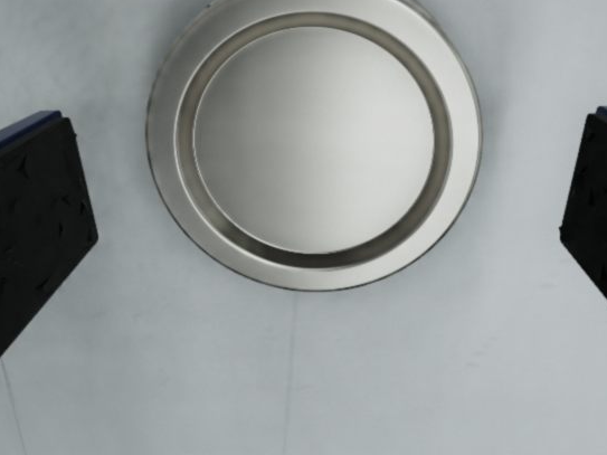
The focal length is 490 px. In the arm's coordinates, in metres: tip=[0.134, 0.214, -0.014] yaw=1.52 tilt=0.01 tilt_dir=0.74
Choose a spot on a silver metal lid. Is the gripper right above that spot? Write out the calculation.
Silver metal lid: at (323, 171)
Spot straight below the gripper: (326, 147)
Gap right in the picture ≈ -0.001 m
Gap up in the picture ≈ -0.005 m
Picture right, in the arm's axes = (cos(yaw), sin(yaw)) = (cos(1.52), sin(1.52)) = (0.051, 0.999)
Picture up, in the arm's axes = (-sin(yaw), cos(yaw)) = (-0.999, 0.051)
Move = gap right * picture right + gap up * picture up = -0.001 * (0.051, 0.999) + (-0.005) * (-0.999, 0.051) = (0.005, -0.001) m
New position = tip + move = (0.134, 0.214) + (0.005, -0.001) = (0.139, 0.213) m
Length of the move = sqrt(0.005^2 + (-0.001)^2) = 0.005 m
Lined up (within 0.02 m)? 0.005 < 0.02, so yes
